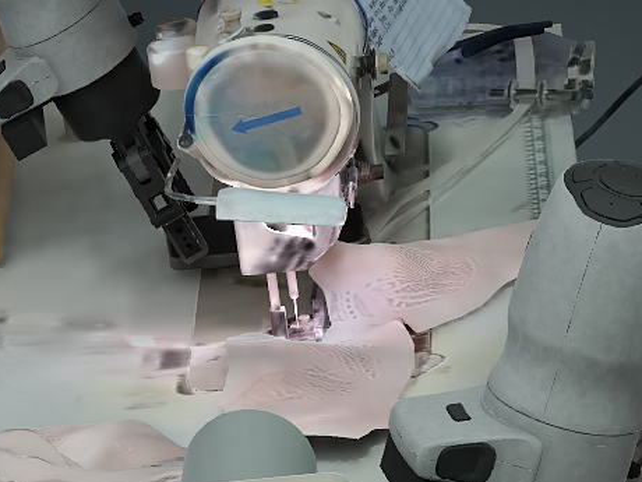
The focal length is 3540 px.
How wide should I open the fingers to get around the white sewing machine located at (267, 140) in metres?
Approx. 0.12 m
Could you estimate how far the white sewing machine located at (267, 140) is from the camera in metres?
Approx. 2.46 m
